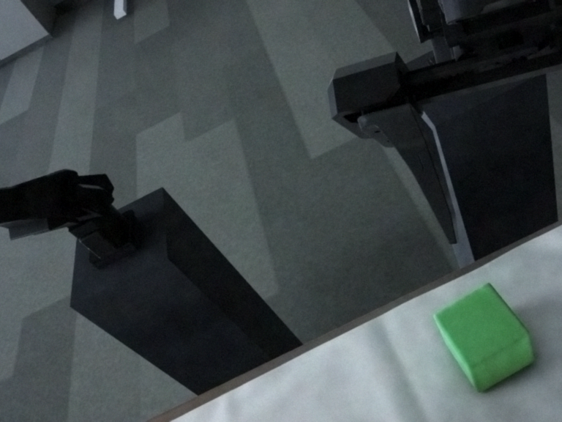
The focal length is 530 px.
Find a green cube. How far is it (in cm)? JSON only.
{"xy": [495, 351], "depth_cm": 44.2}
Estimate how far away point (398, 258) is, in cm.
154.6
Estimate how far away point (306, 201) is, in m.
1.84
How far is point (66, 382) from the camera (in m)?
1.72
